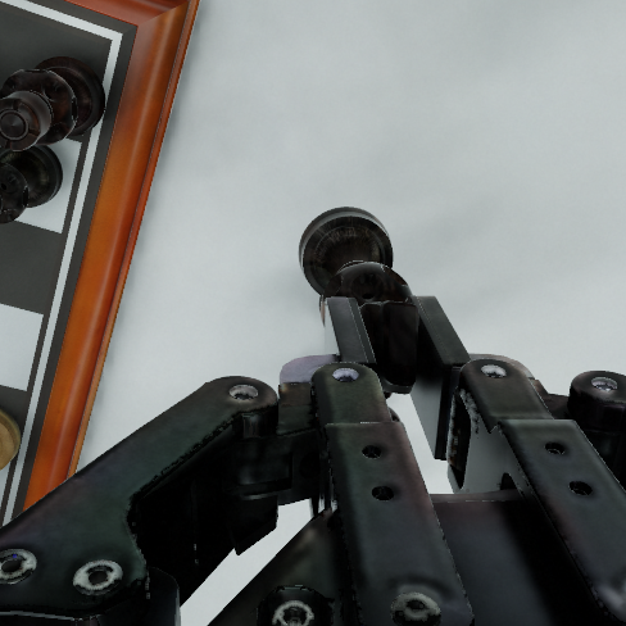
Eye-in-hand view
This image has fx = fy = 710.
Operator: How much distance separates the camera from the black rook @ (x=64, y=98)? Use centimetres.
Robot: It's about 23.2 centimetres away.
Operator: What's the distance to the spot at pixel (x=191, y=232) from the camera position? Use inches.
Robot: Somewhere near 12.8 inches.
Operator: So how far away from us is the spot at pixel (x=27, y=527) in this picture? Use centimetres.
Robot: I'd say 8.8 centimetres.
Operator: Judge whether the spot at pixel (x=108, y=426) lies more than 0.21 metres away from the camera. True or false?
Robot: True.
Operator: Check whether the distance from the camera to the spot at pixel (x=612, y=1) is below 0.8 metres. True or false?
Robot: True.
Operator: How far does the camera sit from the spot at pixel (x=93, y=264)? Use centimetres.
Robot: Its depth is about 30.6 centimetres.
